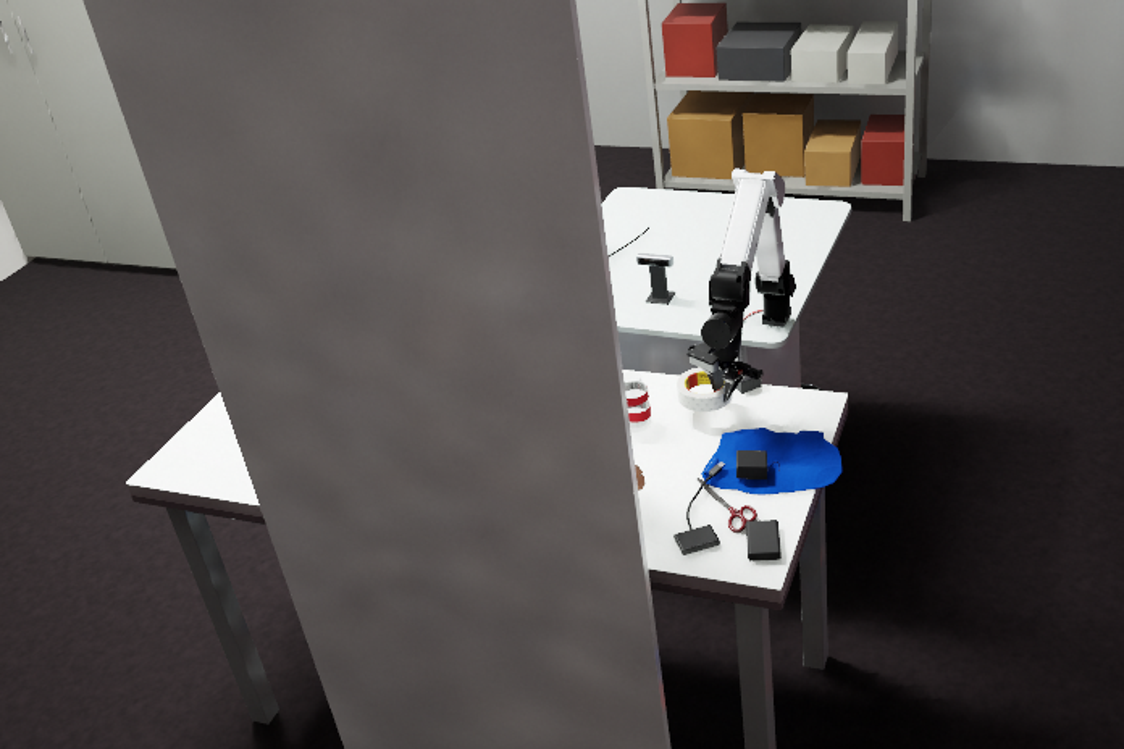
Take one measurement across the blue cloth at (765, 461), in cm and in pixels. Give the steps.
Real size: about 25.8 cm
Edge pixels: (707, 461), (841, 461)
Size in the image = 841 - 707 = 134 px
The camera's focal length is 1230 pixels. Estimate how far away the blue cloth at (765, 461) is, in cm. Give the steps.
Depth = focal length * real size / size in the image = 1230 * 25.8 / 134 = 236.8 cm
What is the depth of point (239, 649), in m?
2.830
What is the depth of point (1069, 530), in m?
3.233
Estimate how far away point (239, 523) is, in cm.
363.7
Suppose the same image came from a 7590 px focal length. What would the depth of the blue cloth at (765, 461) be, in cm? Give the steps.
Depth = focal length * real size / size in the image = 7590 * 25.8 / 134 = 1461.4 cm
